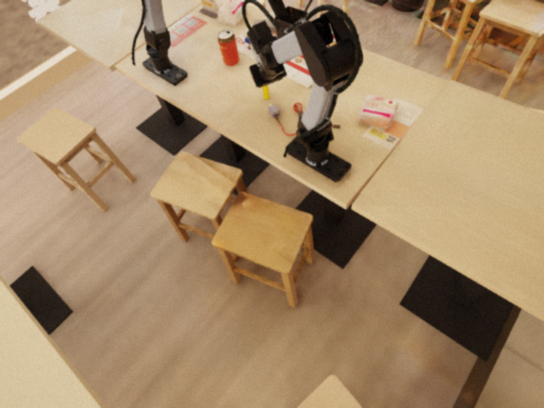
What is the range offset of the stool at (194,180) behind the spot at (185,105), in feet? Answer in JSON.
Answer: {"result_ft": 0.7}
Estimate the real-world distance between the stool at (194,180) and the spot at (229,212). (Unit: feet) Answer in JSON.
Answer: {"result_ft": 0.7}
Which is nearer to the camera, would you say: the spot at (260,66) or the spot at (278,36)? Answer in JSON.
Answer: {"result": "spot at (260,66)"}
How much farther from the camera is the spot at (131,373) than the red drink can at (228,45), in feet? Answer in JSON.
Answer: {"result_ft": 0.8}
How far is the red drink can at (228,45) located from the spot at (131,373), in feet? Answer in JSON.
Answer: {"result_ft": 4.6}
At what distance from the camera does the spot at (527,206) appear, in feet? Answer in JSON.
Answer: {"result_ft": 3.0}
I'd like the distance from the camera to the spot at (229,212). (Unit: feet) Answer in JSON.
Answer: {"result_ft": 4.4}
